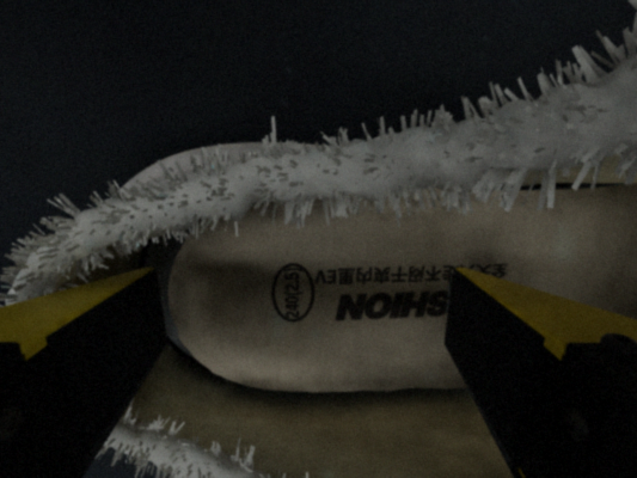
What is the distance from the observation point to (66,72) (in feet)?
0.31

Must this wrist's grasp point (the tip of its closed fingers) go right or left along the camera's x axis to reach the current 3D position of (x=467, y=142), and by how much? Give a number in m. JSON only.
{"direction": "right", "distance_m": 0.017}

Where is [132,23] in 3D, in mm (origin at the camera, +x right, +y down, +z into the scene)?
(-51, -59, 93)

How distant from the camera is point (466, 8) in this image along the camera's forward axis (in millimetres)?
94

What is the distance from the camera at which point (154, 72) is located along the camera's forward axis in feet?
0.32

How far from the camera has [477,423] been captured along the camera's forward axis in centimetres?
9.6

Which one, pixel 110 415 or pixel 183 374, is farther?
pixel 183 374

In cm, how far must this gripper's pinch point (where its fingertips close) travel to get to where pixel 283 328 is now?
1.7

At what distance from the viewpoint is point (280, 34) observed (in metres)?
0.09

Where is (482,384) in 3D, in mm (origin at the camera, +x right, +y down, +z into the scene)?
(30, 26, 62)

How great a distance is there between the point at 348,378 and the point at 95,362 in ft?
0.23

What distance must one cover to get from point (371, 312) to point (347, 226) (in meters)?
0.03

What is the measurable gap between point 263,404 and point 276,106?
8.6cm

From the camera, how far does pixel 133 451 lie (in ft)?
0.24

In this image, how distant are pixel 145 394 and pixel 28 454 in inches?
1.80

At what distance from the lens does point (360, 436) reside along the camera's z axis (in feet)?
0.29

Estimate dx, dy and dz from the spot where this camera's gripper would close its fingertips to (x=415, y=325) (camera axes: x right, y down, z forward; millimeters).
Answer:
(32, 8, 18)

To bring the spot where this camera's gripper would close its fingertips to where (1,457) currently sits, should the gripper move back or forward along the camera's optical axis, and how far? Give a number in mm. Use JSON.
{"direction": "back", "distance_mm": 42}

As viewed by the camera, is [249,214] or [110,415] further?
[249,214]

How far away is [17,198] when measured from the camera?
0.344ft

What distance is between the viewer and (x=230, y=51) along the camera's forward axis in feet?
0.31

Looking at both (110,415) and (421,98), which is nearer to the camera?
(110,415)

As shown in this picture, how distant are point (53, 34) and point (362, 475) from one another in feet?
0.45

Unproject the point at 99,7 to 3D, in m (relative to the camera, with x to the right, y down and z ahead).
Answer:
(-0.059, -0.062, 0.091)

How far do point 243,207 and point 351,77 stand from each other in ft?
0.22
